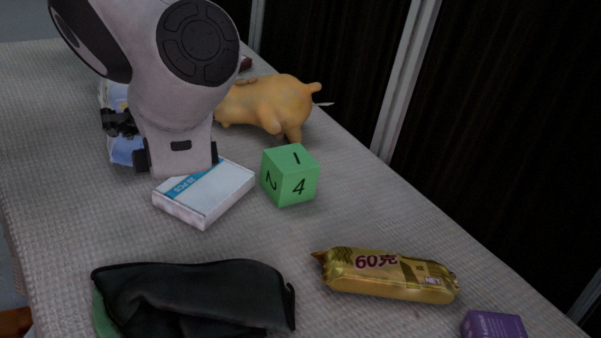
Operator: Checking: how far is the yellow plush toy located at <267, 102> from my camera right now? Reply in plain English.
Robot: That's 883 mm.
Operator: The gold snack package located at <361, 276>: more than 1000 mm from the lens or not?
Robot: no
Operator: How far does the white box located at <222, 185> lie from the point of view of this shot? Reply in plain English.
Robot: Looks like 762 mm.
Operator: how far away is the green cube located at <283, 172> from the camera in this shot
Reply in plain English.
Robot: Estimated at 743 mm.
Operator: From the gold snack package located at <361, 276>, how far is the spot at pixel <321, 249>? Reply in plain English.
Robot: The distance is about 94 mm.
Operator: In terms of depth, which comes first from the camera: the spot at pixel <262, 135> or the spot at pixel <208, 213>? Reply in plain English.
Robot: The spot at pixel <208, 213>, by the look of it.
Operator: Find how much deeper the spot at pixel <529, 337> is than the spot at pixel <175, 95> in this image. Reply in plain English.
Robot: 235 mm.
Operator: the camera and the spot at pixel <310, 243> less than 600 mm apart?
Robot: no
